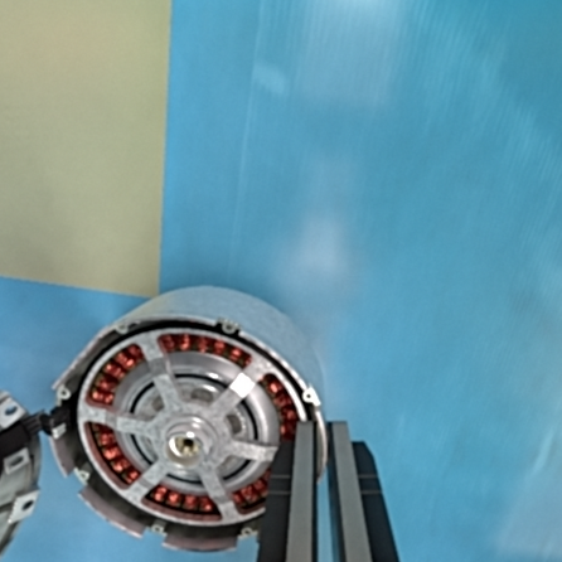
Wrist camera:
(1) The spoked rotor at (x=204, y=437) is how far from the camera? In mm, please.
Solution: 103 mm
(2) What depth does the camera see the spot at (x=13, y=348) at? In mm, please.
Solution: 150 mm
(3) Is the spot at (x=251, y=252) more than 240 mm from where the picture was taken?
Solution: no
(4) Check whether the spot at (x=183, y=512) lies at a greater depth than the spot at (x=266, y=91).
Solution: yes
(5) In this picture, how far from the camera is the spot at (x=121, y=383)? In mm, please.
Solution: 109 mm
